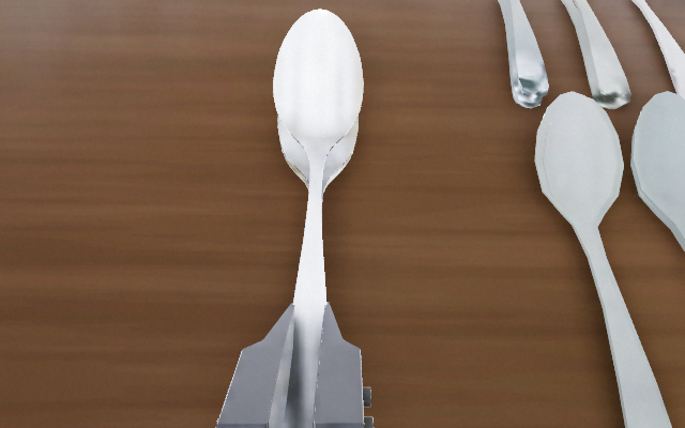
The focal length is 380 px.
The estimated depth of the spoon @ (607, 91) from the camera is 9 inches.
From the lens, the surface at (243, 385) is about 4 inches away.
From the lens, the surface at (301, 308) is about 6 inches away.
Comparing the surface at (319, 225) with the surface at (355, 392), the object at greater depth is the surface at (319, 225).
